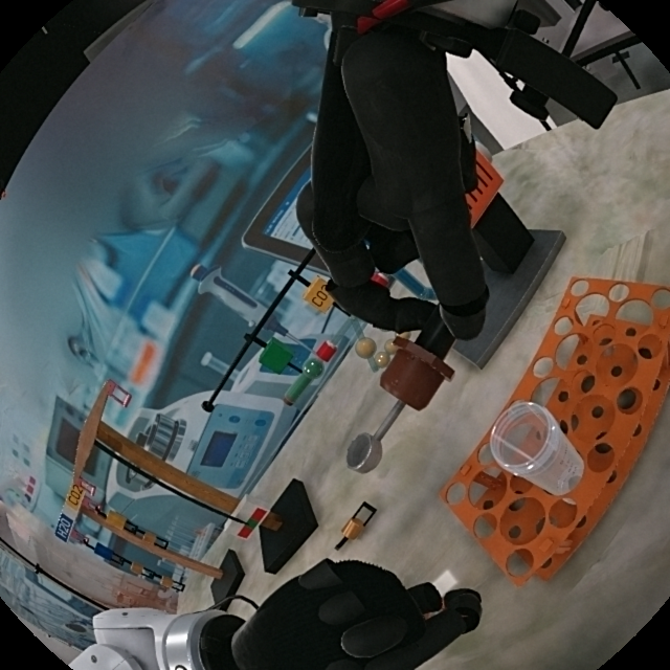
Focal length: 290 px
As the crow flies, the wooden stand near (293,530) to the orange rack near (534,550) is 35.4 cm.
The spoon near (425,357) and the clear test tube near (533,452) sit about 8.6 cm from each other.
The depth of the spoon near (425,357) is 13.3 cm.
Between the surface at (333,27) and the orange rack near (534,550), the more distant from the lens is the orange rack near (534,550).
